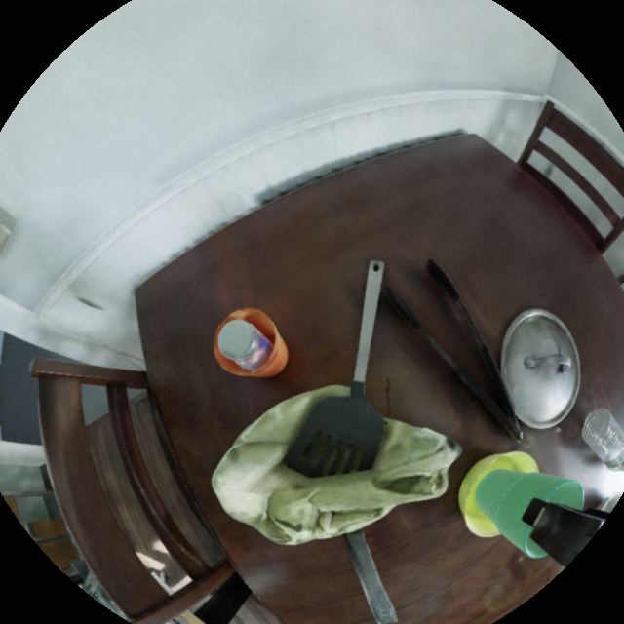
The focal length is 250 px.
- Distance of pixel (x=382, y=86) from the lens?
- Around 33.2 cm.
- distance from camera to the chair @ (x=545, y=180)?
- Around 46.2 cm.
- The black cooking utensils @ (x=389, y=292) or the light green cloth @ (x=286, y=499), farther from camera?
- The black cooking utensils.
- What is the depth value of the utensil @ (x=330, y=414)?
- Around 21.3 cm.
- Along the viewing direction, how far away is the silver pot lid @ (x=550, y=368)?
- Around 24.9 cm.
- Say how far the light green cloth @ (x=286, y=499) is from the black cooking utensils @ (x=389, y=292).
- Around 27.3 cm.
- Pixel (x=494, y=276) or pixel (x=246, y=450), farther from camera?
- Pixel (x=494, y=276).
